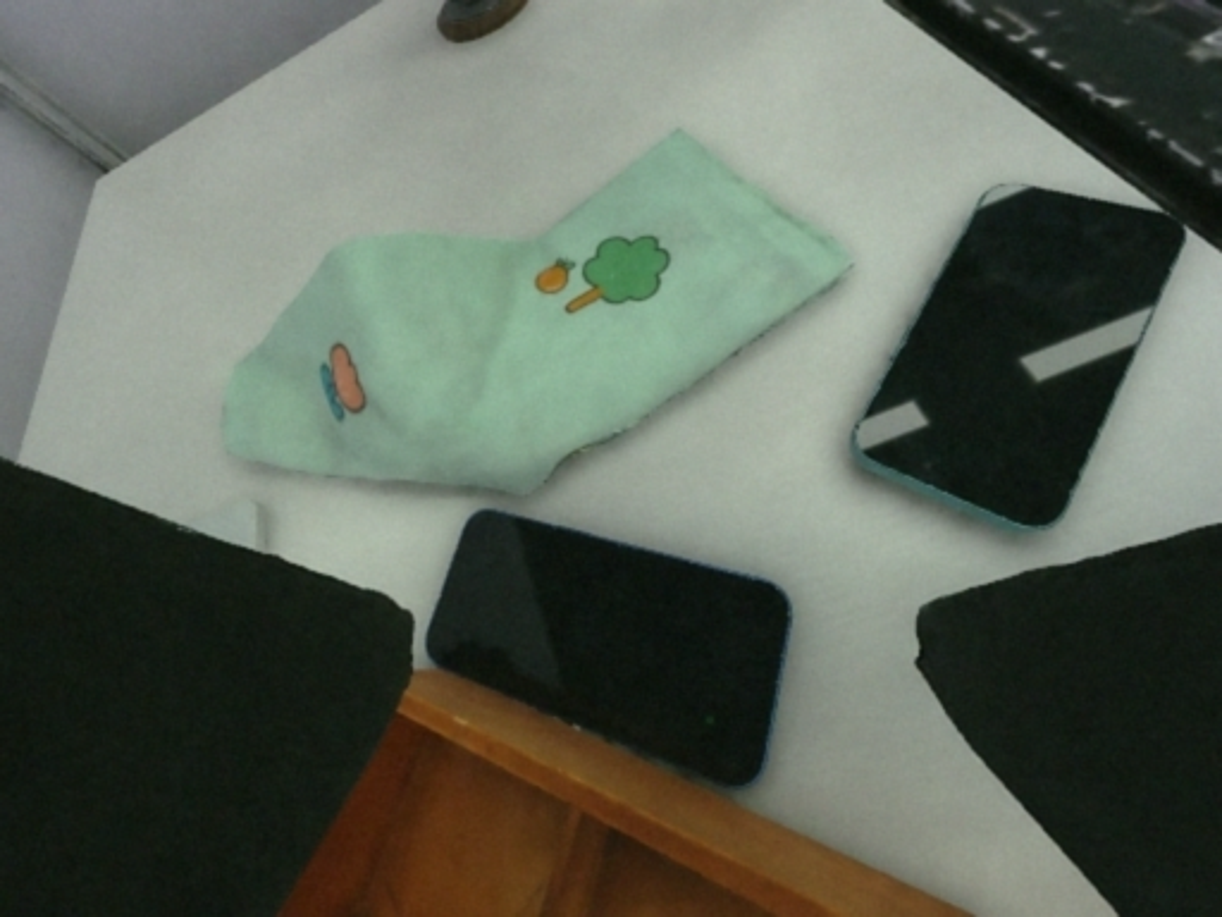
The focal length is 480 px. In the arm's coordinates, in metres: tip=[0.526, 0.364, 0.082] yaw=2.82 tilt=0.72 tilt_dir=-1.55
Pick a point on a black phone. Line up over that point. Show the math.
Black phone: at (1029, 340)
Where the gripper would land: (719, 627)
Gap right in the picture ≈ 0.126 m
Gap up in the picture ≈ 0.101 m
Picture right, in the arm's axes = (cos(yaw), sin(yaw)) = (cos(2.82), sin(2.82)) = (-0.949, 0.316)
Picture up, in the arm's axes = (-sin(yaw), cos(yaw)) = (-0.316, -0.949)
Move = gap right · picture right + gap up · picture up = 0.126 · (-0.949, 0.316) + 0.101 · (-0.316, -0.949) = (-0.151, -0.056) m
New position = tip + move = (0.526, 0.364) + (-0.151, -0.056) = (0.375, 0.308) m
Distance to move = √((-0.151)² + (-0.056)²) = 0.161 m
Already lined up (within 0.02 m)? 0.161 ≥ 0.02, so no
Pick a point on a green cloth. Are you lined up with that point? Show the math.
Green cloth: at (490, 349)
Where the gripper would land: (719, 627)
Gap right in the picture ≈ -0.107 m
Gap up in the picture ≈ 0.140 m
Picture right, in the arm's axes = (cos(yaw), sin(yaw)) = (cos(2.82), sin(2.82)) = (-0.949, 0.316)
Picture up, in the arm's axes = (-sin(yaw), cos(yaw)) = (-0.316, -0.949)
Move = gap right · picture right + gap up · picture up = -0.107 · (-0.949, 0.316) + 0.140 · (-0.316, -0.949) = (0.057, -0.167) m
New position = tip + move = (0.526, 0.364) + (0.057, -0.167) = (0.583, 0.197) m
Distance to move = √(0.057² + (-0.167)²) = 0.176 m
Lined up (within 0.02 m)? 0.176 ≥ 0.02, so no
